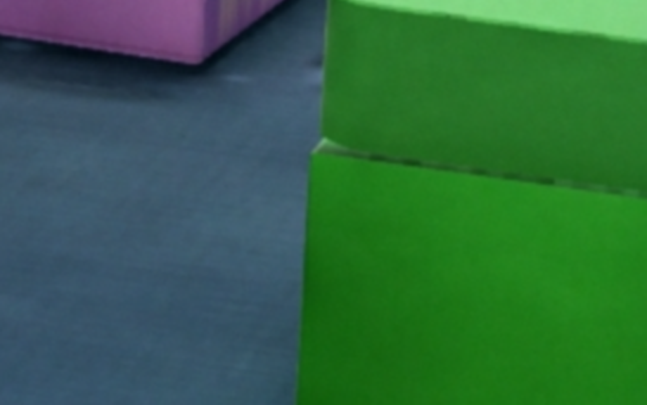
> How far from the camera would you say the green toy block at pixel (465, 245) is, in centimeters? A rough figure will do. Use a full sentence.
The green toy block at pixel (465, 245) sits 49 cm from the camera.
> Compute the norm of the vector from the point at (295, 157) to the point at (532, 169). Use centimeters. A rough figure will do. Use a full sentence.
The point at (532, 169) lies at a distance from the point at (295, 157) of about 13 cm.
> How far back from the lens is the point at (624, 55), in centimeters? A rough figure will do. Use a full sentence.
The depth of the point at (624, 55) is 48 cm.
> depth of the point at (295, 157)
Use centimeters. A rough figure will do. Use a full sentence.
Looking through the camera, the point at (295, 157) is about 61 cm away.
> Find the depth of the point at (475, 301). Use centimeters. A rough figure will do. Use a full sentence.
From where the picture was taken, the point at (475, 301) is about 49 cm away.
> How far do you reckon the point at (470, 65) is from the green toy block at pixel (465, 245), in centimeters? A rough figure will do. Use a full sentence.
The vector from the point at (470, 65) to the green toy block at pixel (465, 245) has a length of 2 cm.
